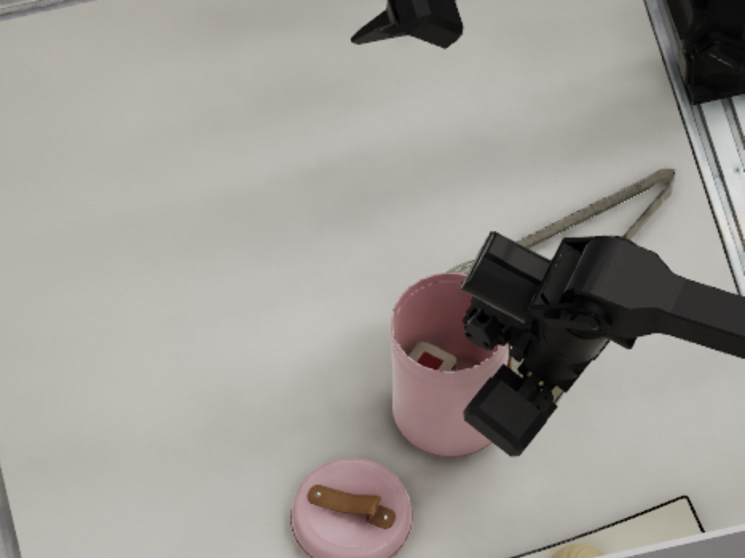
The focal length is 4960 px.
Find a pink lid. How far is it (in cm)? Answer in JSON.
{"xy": [374, 526], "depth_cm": 445.5}
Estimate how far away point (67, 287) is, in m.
4.623
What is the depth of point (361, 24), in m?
4.741
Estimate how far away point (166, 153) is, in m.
4.686
